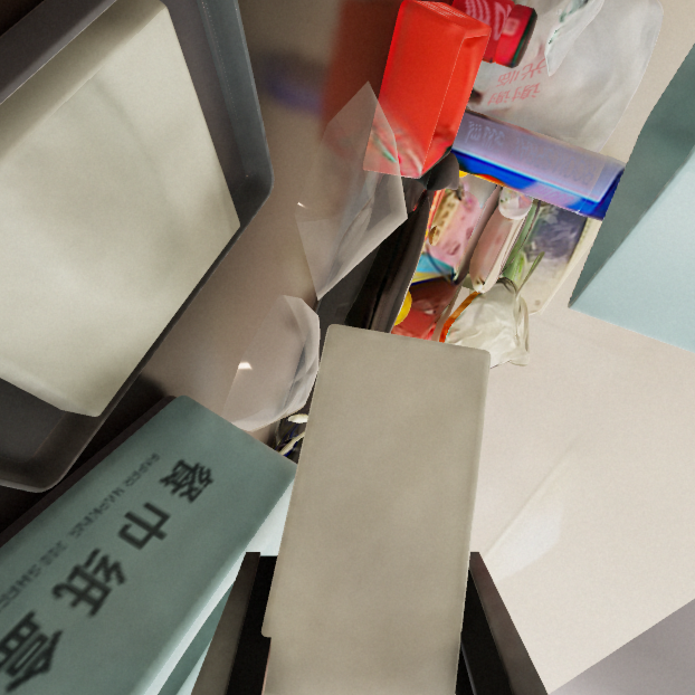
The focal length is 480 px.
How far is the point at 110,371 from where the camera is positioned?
0.539 ft

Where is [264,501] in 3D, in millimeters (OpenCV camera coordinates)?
(-35, 65, 204)

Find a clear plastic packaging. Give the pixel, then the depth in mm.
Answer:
[351, 160], 292 mm

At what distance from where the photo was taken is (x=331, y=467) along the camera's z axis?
12.9 cm

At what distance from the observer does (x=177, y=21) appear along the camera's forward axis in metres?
0.147

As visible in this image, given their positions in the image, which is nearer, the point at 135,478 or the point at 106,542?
the point at 106,542

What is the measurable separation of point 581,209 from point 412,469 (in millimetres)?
451

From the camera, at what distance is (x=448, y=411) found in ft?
0.439

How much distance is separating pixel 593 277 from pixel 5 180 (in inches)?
8.62

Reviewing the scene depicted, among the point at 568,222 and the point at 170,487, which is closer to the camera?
the point at 170,487

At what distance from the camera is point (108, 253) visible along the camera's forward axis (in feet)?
0.462

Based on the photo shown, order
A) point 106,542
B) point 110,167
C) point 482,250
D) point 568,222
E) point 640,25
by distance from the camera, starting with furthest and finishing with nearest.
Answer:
point 568,222 > point 482,250 > point 640,25 > point 106,542 > point 110,167

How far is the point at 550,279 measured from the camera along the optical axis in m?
0.785

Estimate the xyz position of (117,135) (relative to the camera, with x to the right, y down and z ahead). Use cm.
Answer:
(-6.0, -5.5, 12.6)

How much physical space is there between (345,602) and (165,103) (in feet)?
0.466

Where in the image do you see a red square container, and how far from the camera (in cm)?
(413, 110), 32.8 cm

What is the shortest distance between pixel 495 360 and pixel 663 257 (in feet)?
1.806

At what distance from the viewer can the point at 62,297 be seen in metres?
0.132

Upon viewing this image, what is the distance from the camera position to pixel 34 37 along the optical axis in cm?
10.5
